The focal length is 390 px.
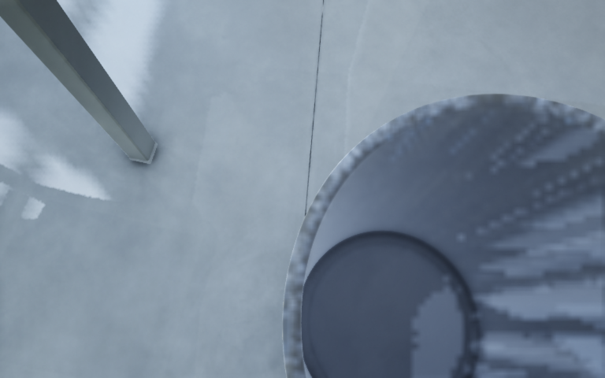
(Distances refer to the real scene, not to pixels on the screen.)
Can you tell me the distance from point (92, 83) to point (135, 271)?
7.59 inches

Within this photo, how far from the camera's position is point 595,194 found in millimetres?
230

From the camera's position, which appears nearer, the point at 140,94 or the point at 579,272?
the point at 579,272

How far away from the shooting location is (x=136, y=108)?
1.492ft

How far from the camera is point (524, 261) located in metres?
0.314

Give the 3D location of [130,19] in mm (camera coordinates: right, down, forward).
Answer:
(-220, -217, 495)

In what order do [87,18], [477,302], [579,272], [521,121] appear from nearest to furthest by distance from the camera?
[521,121] → [579,272] → [477,302] → [87,18]

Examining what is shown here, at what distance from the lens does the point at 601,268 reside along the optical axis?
0.824ft

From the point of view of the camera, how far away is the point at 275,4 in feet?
1.703

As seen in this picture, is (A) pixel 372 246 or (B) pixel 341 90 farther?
(B) pixel 341 90

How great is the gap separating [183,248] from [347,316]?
7.24 inches

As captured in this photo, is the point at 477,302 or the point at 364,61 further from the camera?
the point at 364,61

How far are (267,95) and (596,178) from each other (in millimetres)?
345

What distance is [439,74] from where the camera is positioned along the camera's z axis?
501mm

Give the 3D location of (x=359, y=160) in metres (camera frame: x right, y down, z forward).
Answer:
(0.027, -0.013, 0.181)

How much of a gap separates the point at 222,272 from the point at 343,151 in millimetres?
193

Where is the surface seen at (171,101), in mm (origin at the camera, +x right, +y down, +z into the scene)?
(-156, -105, 461)

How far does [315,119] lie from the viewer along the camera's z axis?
467 millimetres

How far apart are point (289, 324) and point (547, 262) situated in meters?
0.235

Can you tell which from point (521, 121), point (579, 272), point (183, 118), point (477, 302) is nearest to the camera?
point (521, 121)

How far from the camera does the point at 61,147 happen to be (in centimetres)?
43.3

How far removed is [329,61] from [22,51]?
37.5 centimetres

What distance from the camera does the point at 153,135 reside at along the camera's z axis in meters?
0.445
